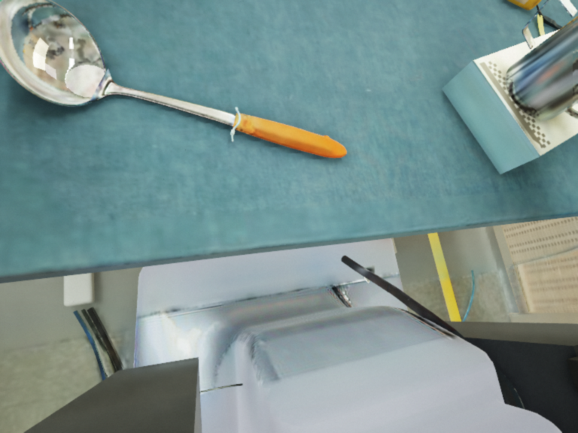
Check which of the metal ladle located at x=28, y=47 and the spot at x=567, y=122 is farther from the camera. the spot at x=567, y=122
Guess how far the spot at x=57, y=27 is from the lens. 24.3 cm
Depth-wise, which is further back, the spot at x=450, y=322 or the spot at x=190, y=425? the spot at x=450, y=322
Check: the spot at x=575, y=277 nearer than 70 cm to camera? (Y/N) N
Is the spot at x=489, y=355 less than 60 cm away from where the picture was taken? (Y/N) Y
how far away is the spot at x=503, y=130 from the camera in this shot 32.9 cm
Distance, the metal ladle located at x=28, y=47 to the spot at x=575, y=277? 141.6 cm
